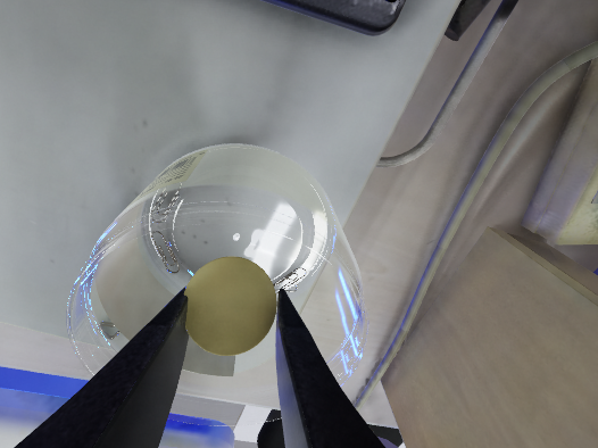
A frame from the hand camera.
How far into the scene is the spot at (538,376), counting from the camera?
0.191 m or so.
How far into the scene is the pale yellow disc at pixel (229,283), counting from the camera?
0.097 m or so.
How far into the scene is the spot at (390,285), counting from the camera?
0.266 m or so.
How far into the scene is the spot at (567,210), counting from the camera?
0.207 m or so.
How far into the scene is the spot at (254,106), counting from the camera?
0.122 m or so.
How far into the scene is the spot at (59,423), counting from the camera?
0.054 m or so.
